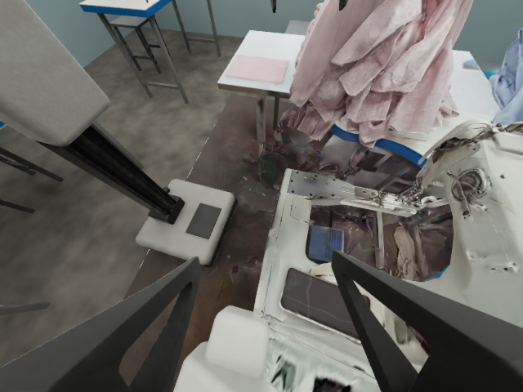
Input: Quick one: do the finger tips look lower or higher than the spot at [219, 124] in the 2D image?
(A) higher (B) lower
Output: (B)
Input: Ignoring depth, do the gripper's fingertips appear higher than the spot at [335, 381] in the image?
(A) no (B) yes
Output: (B)
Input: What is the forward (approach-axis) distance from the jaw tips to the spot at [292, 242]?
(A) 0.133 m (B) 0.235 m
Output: (B)
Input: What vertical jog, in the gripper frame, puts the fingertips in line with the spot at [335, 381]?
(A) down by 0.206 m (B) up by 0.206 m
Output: (A)
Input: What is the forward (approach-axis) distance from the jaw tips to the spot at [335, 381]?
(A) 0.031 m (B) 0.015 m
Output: (B)
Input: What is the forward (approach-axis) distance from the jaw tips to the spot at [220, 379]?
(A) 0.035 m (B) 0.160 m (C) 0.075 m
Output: (A)
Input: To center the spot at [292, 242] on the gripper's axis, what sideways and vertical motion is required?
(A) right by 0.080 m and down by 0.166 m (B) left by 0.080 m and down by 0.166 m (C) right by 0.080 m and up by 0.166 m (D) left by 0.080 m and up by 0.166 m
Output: (A)
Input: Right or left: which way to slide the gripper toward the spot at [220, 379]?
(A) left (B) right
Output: (A)
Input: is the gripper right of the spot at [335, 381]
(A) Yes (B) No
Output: (B)
